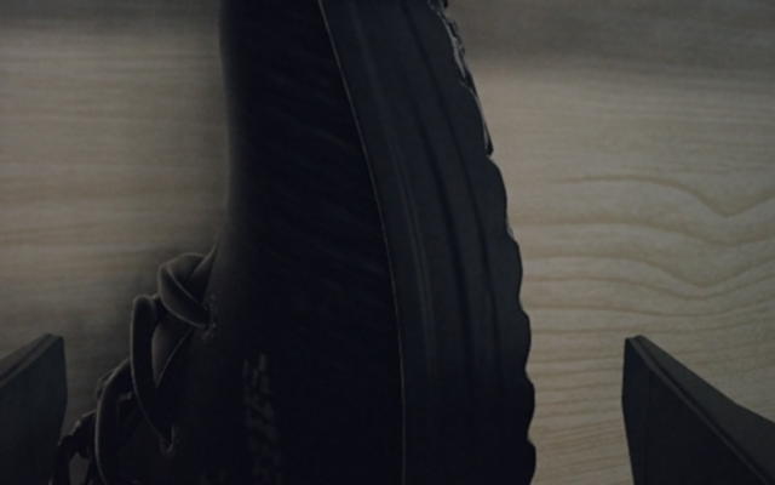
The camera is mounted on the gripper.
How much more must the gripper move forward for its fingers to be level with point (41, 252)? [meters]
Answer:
approx. 0.072 meters
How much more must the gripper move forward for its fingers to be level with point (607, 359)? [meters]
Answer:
approx. 0.133 meters
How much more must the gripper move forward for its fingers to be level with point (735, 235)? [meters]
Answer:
approx. 0.142 meters
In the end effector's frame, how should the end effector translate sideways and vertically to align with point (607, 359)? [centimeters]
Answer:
right: 7.7 centimeters; down: 4.1 centimeters
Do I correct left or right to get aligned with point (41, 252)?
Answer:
left
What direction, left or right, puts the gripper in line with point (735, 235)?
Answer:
right
